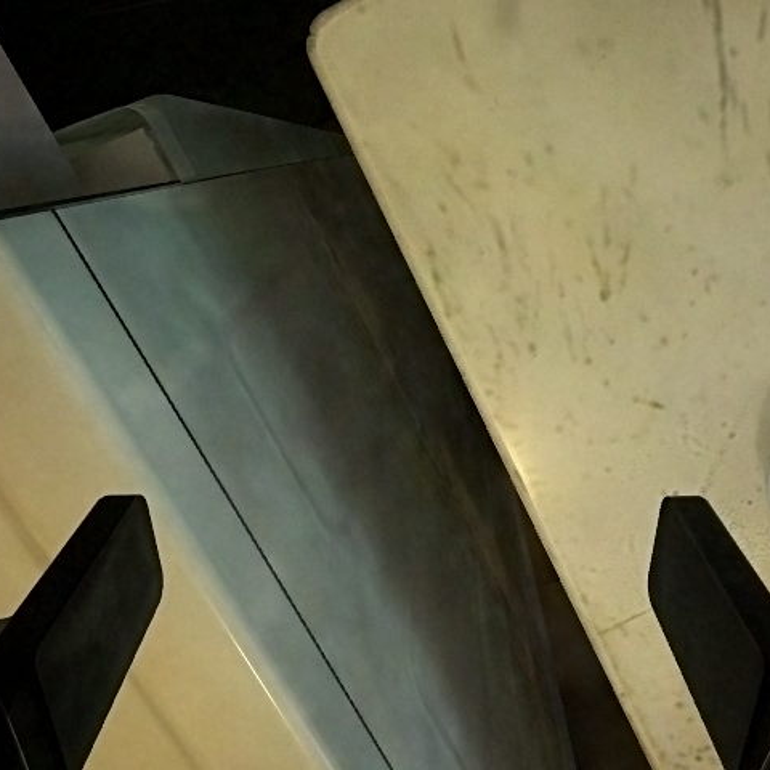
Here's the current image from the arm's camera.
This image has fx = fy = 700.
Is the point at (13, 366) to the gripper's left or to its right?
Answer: left
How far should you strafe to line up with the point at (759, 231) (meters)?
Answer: right 0.131 meters
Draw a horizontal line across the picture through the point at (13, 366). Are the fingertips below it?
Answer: yes
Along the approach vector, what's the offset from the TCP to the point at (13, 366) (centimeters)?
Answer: 7.4 centimeters
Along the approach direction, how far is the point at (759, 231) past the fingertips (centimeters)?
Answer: 15.2 centimeters
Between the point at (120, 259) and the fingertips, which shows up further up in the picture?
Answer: the point at (120, 259)
